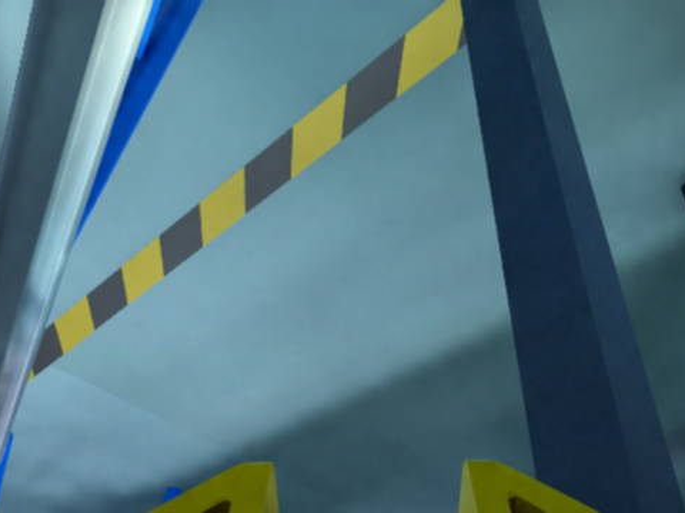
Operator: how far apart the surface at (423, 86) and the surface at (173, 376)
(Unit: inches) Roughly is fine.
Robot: I'd say 24in.
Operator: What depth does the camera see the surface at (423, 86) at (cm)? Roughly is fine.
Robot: It's 80cm away.
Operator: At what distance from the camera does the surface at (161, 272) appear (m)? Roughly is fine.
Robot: The camera is 1.01m from the surface at (161, 272).
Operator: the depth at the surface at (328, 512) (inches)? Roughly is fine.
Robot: About 58in from the camera.
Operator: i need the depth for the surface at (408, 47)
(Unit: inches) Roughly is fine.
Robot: 30in from the camera.
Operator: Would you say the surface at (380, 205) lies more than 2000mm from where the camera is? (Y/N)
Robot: N.
